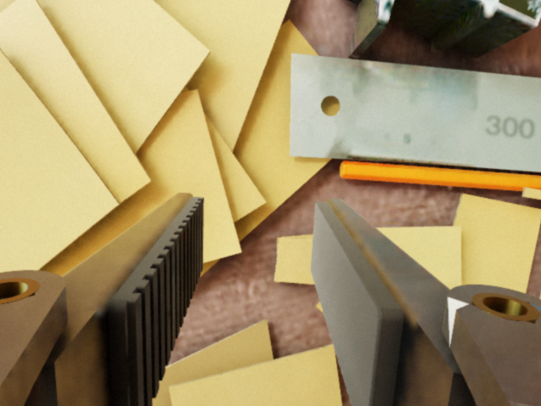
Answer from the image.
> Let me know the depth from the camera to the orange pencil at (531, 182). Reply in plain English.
0.168 m, roughly.
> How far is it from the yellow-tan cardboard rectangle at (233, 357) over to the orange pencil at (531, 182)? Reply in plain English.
Straight line: 0.139 m.
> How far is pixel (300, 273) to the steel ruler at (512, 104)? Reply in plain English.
~0.109 m
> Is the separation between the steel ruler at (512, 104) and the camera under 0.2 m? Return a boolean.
True
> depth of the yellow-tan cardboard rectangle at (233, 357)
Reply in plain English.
0.163 m from the camera.
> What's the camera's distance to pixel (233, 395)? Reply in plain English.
The camera is 0.160 m from pixel (233, 395).
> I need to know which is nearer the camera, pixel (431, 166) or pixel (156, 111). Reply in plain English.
Going with pixel (156, 111).
